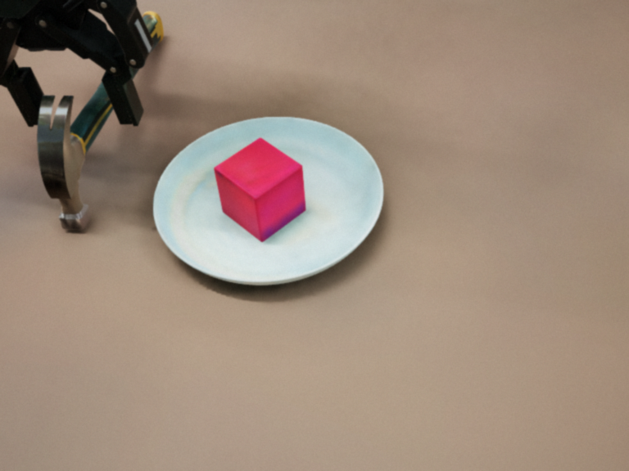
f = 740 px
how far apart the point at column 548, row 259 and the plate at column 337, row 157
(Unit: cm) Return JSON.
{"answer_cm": 19.4}
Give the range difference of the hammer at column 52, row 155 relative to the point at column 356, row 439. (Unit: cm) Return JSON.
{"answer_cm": 8.3}
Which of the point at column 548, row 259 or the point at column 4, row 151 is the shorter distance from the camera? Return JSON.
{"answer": "point at column 548, row 259"}
